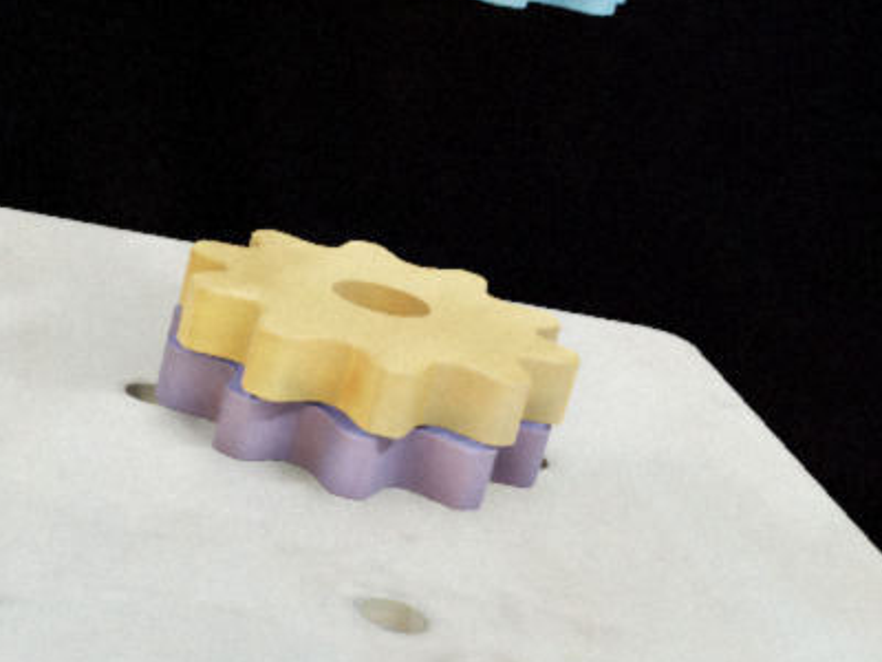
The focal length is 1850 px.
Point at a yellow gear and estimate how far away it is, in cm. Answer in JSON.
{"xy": [386, 367], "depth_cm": 22.4}
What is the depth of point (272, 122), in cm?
54.6
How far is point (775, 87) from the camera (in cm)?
46.5
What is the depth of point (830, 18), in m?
0.456
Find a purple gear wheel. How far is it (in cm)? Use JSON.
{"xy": [329, 451], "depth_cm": 23.0}
